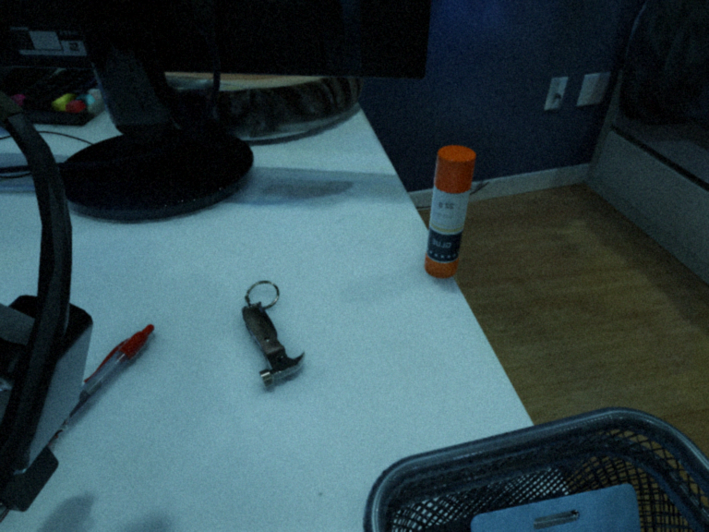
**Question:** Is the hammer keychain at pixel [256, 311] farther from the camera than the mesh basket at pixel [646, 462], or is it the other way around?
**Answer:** the hammer keychain

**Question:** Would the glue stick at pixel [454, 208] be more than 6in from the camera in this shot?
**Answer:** yep

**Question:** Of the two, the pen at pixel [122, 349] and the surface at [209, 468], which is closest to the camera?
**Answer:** the surface at [209, 468]

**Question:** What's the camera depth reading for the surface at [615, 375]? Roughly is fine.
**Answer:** 49in

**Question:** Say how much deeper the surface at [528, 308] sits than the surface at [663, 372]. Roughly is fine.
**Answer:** 7in

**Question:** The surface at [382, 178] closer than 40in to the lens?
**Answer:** yep

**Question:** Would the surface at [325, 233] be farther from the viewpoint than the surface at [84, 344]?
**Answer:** yep

